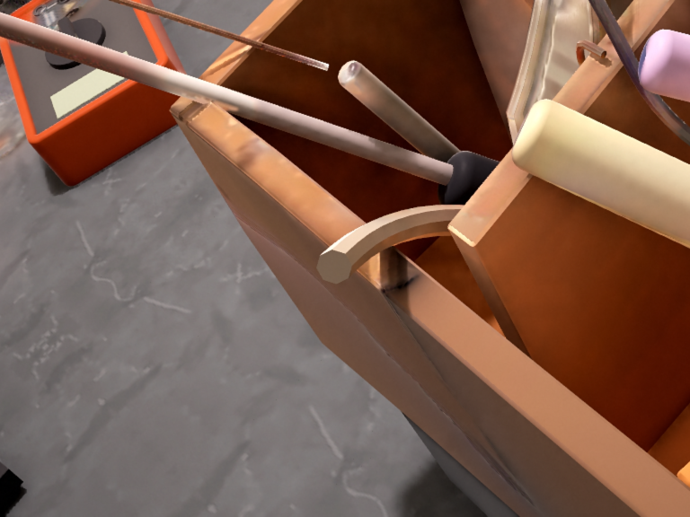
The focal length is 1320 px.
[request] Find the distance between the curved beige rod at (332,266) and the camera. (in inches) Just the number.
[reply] 9.2
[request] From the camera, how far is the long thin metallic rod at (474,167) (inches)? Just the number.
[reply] 13.2
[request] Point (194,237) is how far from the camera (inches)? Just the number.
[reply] 21.7
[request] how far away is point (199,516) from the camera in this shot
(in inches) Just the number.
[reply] 17.9
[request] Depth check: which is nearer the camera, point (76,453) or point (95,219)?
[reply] point (76,453)
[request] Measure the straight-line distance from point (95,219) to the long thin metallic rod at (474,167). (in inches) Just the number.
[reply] 11.5
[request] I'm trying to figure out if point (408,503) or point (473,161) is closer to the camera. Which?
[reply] point (473,161)
